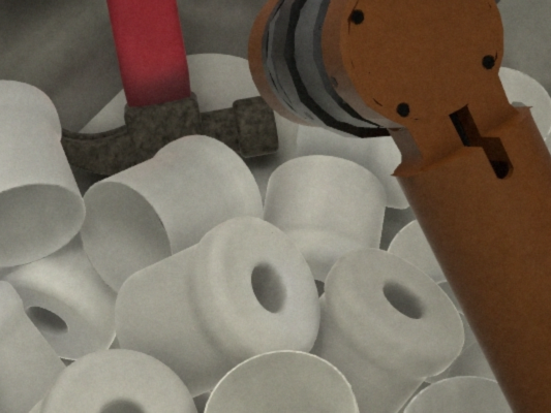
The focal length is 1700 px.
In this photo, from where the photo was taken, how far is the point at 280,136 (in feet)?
2.62

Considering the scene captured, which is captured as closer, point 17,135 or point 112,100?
point 17,135

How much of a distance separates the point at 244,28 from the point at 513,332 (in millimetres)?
411

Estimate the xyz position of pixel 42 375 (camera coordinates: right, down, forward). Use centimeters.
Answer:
(-9.2, 6.7, 67.5)

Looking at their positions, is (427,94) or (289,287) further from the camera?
(289,287)

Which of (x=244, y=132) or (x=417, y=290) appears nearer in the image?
(x=417, y=290)

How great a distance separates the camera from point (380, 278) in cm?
64.5

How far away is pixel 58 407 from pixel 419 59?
0.692ft

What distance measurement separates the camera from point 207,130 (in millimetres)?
769

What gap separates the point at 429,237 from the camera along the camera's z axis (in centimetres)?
45.6

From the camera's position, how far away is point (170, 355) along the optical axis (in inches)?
24.45

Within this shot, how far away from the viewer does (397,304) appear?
2.153 feet

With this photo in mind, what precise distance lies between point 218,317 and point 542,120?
0.728ft

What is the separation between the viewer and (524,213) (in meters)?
0.44

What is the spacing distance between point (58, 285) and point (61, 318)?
0.04 meters

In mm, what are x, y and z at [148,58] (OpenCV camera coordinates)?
(-57, -66, 759)

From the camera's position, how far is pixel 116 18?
0.76 metres
